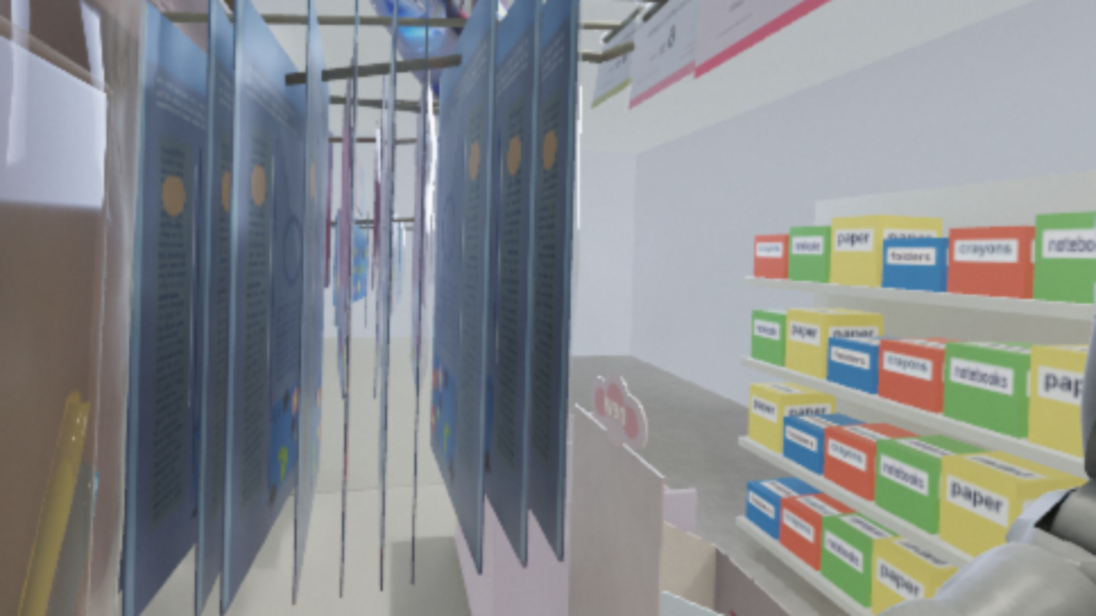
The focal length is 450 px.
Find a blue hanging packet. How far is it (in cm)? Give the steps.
Location: (465, 277)
Opposite edges: (455, 516), (469, 15)
Size in pixels = sqrt((469 - 455)^2 + (516 - 15)^2) = 501 px
True size ≈ 18.8 cm
Distance from the camera = focal length * true size / size in pixels = 450 * 18.8 / 501 = 16.9 cm
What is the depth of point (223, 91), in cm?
14.6
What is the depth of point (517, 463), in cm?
14.7
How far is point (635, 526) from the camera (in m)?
0.22
